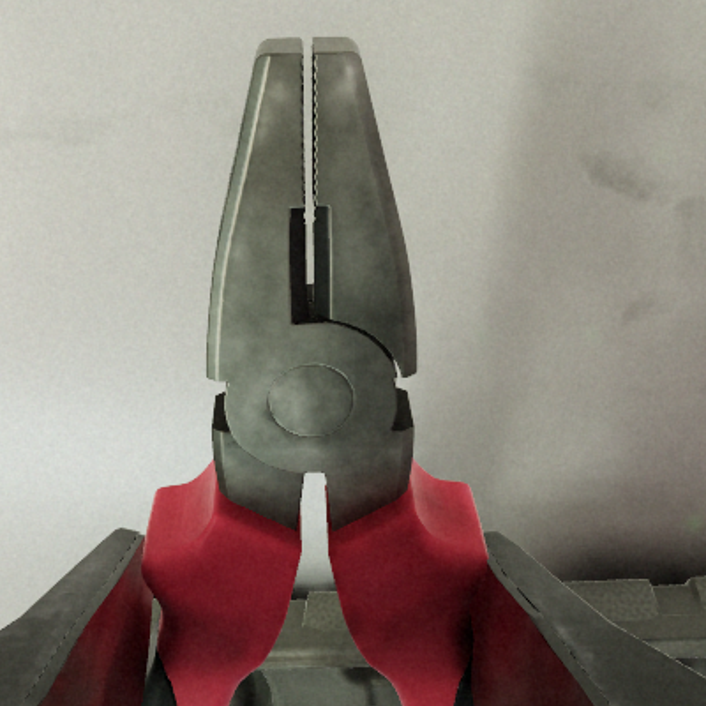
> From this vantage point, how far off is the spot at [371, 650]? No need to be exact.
13 centimetres
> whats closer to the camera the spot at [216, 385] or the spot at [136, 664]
the spot at [136, 664]
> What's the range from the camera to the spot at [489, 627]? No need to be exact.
13 centimetres
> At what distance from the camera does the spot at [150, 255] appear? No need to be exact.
19 centimetres
